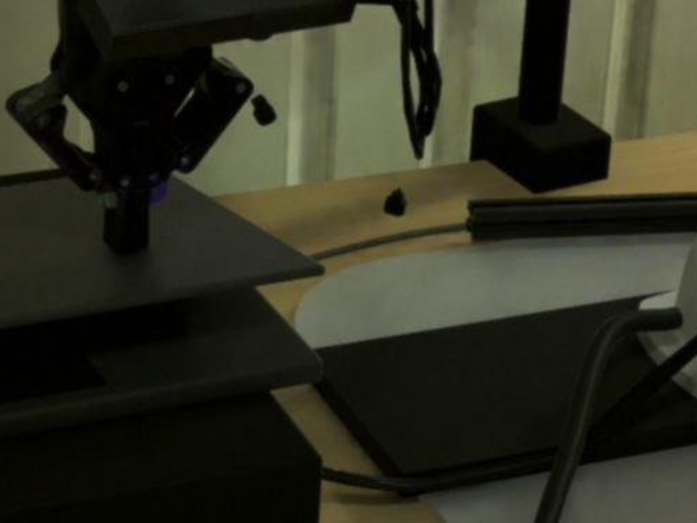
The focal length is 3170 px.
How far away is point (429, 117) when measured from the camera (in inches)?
60.61

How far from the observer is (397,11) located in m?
1.576

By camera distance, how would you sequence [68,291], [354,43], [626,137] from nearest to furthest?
[68,291] < [354,43] < [626,137]

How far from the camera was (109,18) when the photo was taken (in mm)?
1464

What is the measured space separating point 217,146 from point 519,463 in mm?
1114

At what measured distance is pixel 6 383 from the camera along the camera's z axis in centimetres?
158.6

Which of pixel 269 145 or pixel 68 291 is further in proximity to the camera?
pixel 269 145

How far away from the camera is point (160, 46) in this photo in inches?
58.30

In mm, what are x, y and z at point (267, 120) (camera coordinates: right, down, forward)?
(-36, -64, 1427)

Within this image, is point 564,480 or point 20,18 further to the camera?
point 20,18

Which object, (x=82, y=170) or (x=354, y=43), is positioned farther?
(x=354, y=43)

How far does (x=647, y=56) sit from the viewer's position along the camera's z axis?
9.856ft

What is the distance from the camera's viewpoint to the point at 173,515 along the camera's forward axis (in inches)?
60.99

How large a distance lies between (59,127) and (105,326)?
0.405 ft

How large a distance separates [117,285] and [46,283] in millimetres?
37

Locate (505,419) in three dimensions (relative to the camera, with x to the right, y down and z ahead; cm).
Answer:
(8.7, 8.7, 174.7)

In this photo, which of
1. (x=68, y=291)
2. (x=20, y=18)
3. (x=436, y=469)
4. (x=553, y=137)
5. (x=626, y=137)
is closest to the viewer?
(x=68, y=291)

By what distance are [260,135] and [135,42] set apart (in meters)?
1.337

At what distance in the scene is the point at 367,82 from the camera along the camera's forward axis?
2.843 meters

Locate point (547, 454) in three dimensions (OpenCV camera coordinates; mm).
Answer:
(108, 105, 1722)

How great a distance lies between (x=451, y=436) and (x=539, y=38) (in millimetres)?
404

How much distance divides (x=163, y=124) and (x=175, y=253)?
75 mm

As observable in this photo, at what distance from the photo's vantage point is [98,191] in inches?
63.51
